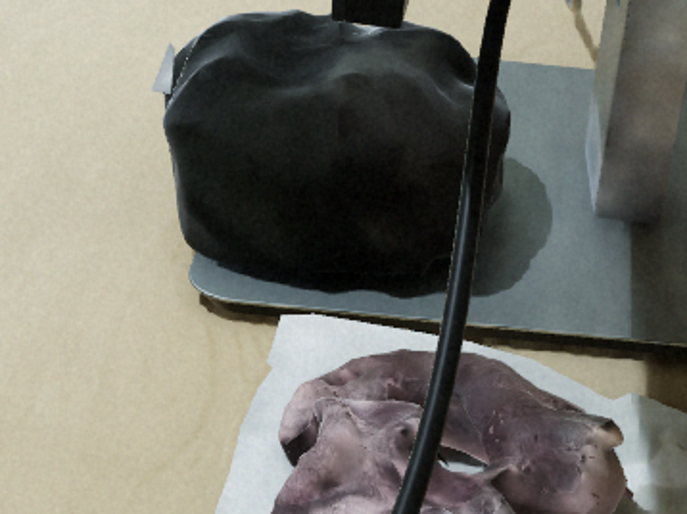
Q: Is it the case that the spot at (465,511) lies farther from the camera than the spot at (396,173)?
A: no
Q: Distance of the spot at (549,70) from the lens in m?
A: 0.720 m
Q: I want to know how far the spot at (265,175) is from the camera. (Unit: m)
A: 0.509 m
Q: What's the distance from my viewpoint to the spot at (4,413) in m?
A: 0.463 m
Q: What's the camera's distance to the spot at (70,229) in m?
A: 0.567 m
